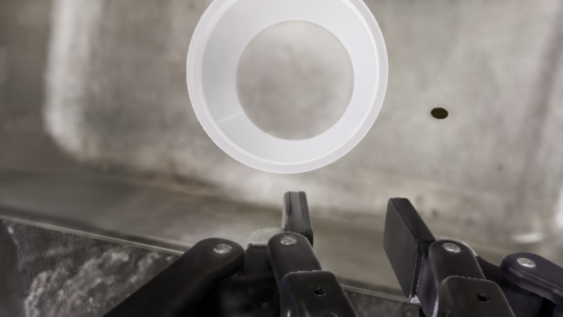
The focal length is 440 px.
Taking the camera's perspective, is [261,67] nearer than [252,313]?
No

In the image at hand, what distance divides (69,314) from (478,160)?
276mm

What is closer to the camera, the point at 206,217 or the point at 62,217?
the point at 62,217

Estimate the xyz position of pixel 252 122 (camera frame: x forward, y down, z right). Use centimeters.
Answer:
(33.1, -2.7, -2.2)

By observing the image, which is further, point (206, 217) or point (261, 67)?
point (261, 67)

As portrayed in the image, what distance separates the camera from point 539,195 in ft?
1.023

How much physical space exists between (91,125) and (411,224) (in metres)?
0.278

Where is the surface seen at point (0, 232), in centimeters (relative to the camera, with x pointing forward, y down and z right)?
(21.1, 3.5, -13.5)

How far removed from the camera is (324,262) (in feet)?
0.721

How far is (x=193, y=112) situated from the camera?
0.334m

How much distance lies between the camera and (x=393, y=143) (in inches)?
12.68

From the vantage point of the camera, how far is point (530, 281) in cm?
11.2

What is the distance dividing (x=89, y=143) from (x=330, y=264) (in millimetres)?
220

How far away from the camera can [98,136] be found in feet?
1.119

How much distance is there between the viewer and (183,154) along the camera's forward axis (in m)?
0.336

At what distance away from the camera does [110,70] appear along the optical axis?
33.7 centimetres

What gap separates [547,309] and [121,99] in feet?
1.003
